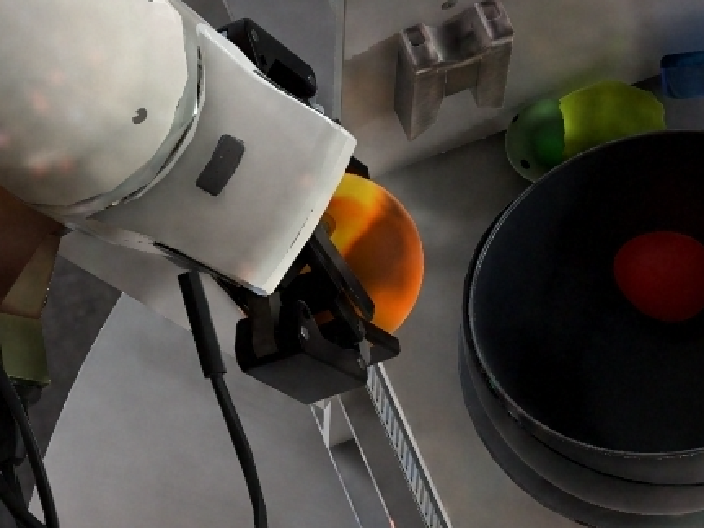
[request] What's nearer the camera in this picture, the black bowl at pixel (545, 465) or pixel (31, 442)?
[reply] pixel (31, 442)
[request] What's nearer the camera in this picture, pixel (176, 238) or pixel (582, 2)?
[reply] pixel (176, 238)
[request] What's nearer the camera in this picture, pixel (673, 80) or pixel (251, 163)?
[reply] pixel (251, 163)
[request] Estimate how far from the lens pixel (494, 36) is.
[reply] 1.25 m
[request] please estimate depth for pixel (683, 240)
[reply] 1.33 m
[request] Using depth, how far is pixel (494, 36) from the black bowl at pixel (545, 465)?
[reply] 0.18 m
